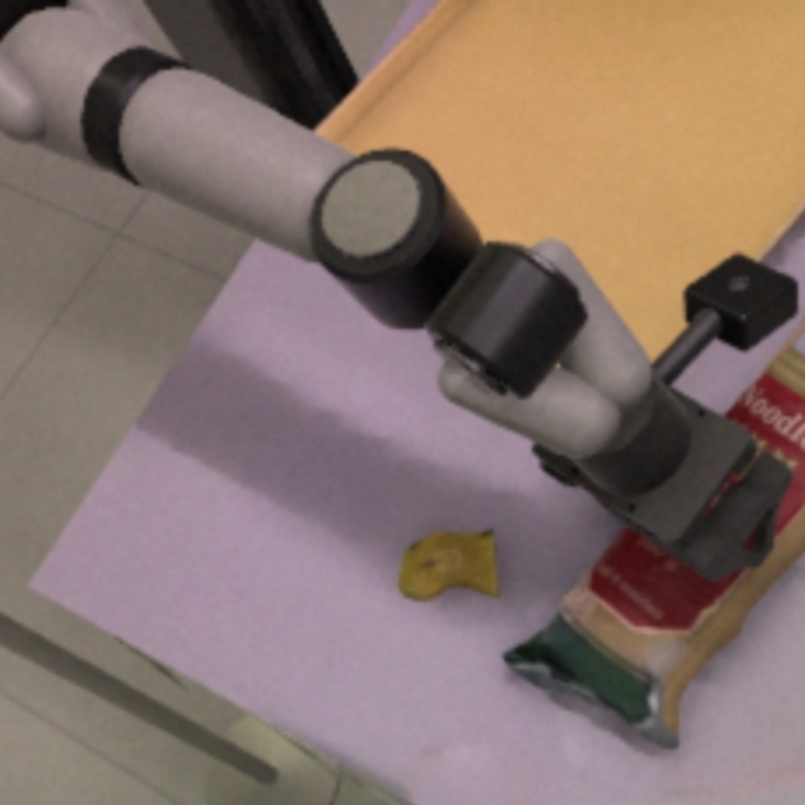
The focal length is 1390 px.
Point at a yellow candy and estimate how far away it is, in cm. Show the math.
Pixel: (418, 579)
Edges: (399, 568), (496, 563)
Size in the image = sqrt((496 - 399)^2 + (568 - 563)^2) = 97 px
True size ≈ 5.8 cm
Depth = focal length * true size / size in the image = 1390 * 5.8 / 97 = 83.1 cm
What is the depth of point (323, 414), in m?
0.868
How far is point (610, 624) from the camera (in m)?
0.734
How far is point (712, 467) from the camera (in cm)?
65.7
